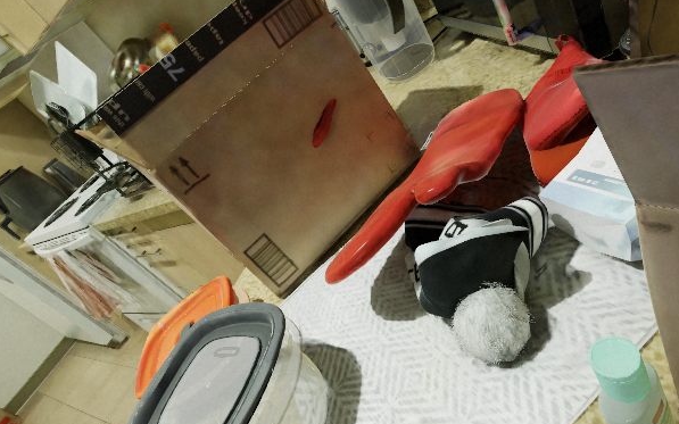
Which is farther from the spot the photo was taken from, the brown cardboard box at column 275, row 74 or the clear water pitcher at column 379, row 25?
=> The clear water pitcher
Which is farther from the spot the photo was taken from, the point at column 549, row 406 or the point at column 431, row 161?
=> The point at column 431, row 161
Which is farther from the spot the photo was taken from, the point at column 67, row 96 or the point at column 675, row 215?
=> The point at column 67, row 96
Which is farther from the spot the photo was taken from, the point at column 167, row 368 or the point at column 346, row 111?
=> The point at column 346, row 111
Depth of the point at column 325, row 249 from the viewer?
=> 0.628 m
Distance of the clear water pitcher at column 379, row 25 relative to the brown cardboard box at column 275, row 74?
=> 0.397 m
